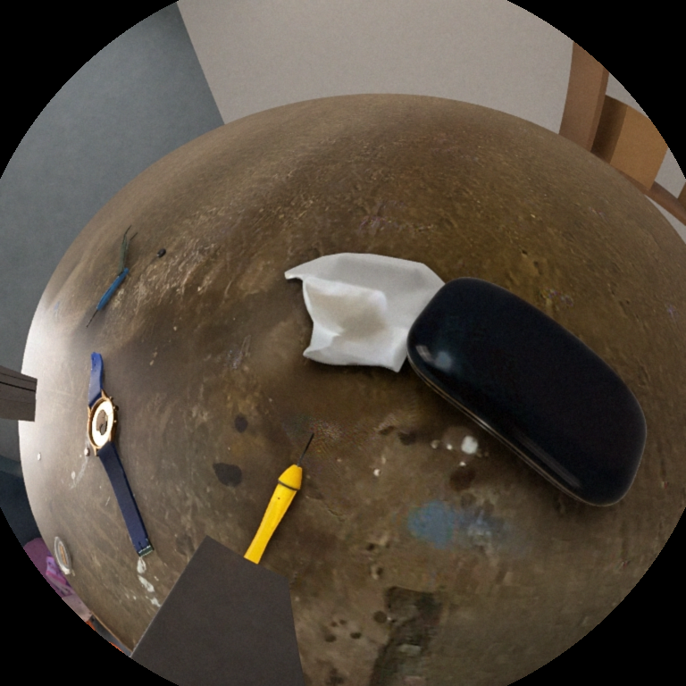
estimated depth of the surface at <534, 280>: 13.1 centimeters
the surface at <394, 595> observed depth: 7.2 centimeters
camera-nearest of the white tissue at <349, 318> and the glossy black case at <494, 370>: The glossy black case
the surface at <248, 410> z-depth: 12.3 centimeters
